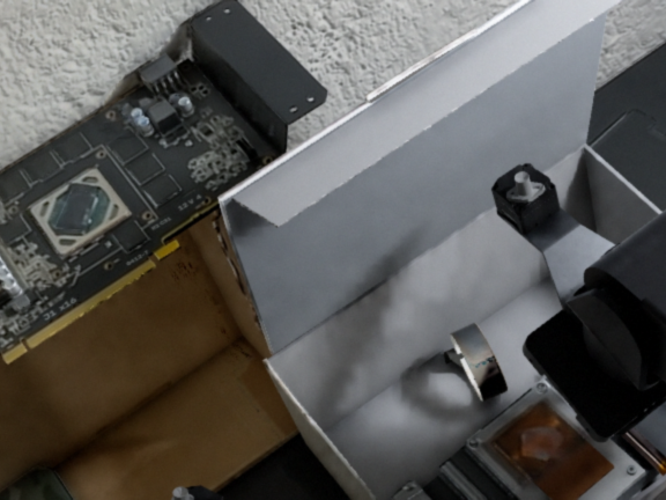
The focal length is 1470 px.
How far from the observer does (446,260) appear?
2.871 feet

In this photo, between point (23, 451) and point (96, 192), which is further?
point (23, 451)

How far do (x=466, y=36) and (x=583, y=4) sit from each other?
58 millimetres

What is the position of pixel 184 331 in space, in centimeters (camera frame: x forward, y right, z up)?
(93.8, -9.5, -5.2)

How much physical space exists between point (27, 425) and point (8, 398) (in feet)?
0.10

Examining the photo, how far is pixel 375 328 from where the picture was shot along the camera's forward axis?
0.88m

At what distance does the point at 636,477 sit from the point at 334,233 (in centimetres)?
23.0

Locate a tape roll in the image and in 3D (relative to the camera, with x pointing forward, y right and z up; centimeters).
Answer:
[474, 358], at (86.9, 8.4, -6.4)

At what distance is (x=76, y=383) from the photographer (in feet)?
2.98

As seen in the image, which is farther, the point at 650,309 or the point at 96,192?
the point at 96,192

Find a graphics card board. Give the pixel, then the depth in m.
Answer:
(57, 210), 0.737 m

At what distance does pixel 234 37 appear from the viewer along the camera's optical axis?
0.76 metres

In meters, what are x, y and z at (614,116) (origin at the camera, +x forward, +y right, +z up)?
(1.015, 0.195, 0.092)

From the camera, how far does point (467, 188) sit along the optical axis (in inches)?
32.30

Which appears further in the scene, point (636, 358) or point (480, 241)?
point (480, 241)

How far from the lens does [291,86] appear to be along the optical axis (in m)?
0.73

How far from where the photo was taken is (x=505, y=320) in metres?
0.93

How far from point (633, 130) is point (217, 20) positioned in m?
0.36

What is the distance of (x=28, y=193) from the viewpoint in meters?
0.75
